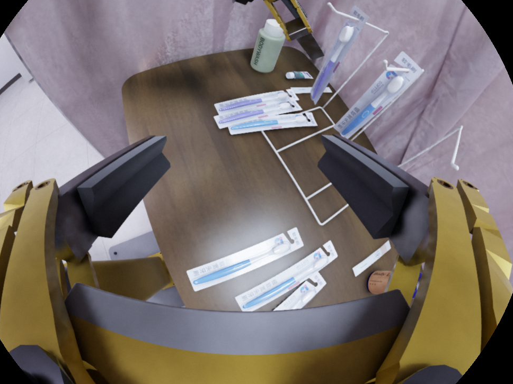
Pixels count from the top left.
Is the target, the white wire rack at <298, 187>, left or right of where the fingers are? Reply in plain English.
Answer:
In the photo, the white wire rack at <298, 187> is found to the right of the gripper.
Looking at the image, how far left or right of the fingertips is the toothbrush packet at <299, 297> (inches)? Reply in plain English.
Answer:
To be in line with the toothbrush packet at <299, 297>, the fingertips should slide 4.1 in right.
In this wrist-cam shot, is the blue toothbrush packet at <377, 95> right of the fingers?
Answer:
yes
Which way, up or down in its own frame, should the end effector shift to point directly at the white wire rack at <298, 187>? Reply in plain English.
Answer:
To aim directly at the white wire rack at <298, 187>, the end effector must shift, in its own frame, down.
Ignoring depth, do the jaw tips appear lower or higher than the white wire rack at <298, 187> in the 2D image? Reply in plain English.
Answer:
In the 2D image, the jaw tips appear higher than the white wire rack at <298, 187>.
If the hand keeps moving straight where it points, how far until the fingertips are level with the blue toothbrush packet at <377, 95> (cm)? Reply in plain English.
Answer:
Depth-wise, along the approach, the blue toothbrush packet at <377, 95> lies in front of the fingers by 16.0 cm.
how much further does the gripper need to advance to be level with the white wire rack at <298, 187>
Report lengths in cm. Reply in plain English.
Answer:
The remaining forward travel before the fingers are even with the white wire rack at <298, 187> is 23.1 cm.
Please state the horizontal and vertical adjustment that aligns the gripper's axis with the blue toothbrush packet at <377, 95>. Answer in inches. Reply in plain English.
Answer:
To center the blue toothbrush packet at <377, 95> on the tool axis, the gripper moves 8.3 in right and 2.1 in up.
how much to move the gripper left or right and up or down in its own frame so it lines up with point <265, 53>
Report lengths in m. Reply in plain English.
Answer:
The sideways and vertical offset from the gripper's axis to point <265, 53> is 0.051 m right and 0.145 m up.
